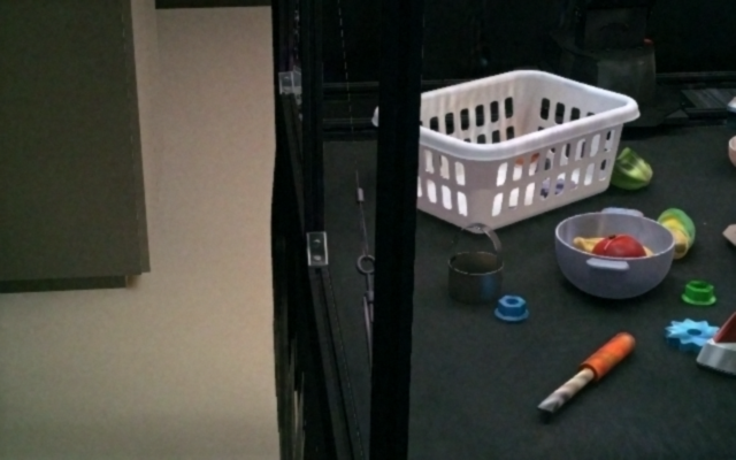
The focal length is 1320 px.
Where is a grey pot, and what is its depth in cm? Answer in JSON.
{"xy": [654, 237], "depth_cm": 135.4}
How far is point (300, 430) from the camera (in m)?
1.360
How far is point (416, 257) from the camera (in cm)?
140.1
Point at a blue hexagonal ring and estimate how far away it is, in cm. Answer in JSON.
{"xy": [511, 312], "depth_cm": 126.1}
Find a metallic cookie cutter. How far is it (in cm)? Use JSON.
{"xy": [478, 288], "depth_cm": 128.5}
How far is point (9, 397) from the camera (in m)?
2.632
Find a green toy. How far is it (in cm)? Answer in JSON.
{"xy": [635, 169], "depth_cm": 156.6}
